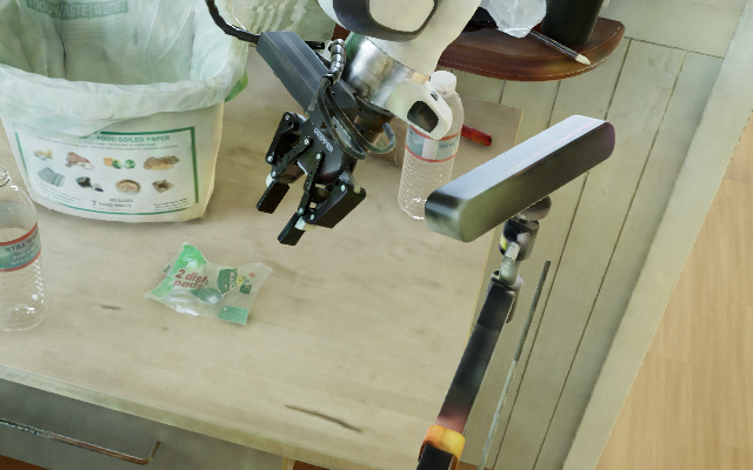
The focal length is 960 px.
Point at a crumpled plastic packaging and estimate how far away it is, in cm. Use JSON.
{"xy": [198, 289], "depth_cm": 103.9}
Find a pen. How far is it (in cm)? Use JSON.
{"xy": [572, 53], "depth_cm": 120.7}
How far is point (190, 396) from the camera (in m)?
0.956
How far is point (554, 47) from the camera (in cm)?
121.9
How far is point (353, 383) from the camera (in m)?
0.989
